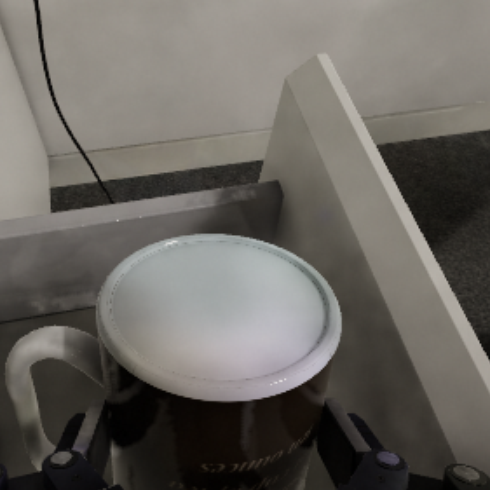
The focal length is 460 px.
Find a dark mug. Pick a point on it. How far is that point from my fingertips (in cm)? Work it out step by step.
Where the fingertips would meet: at (212, 408), depth ≈ 18.8 cm
Dark mug: at (182, 347), depth ≈ 14.4 cm
Forward = object depth − fingertip depth = 14.4 − 18.8 = -4.4 cm
Right of the fingertips ≈ -1.2 cm
Down from the fingertips ≈ -3.5 cm
Straight-line distance = √(forward² + right² + down²) = √((-4.4)² + (-1.2)² + (-3.5)²) = 5.7 cm
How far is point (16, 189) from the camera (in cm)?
73.6
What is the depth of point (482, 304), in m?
1.070
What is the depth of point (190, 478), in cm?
15.1
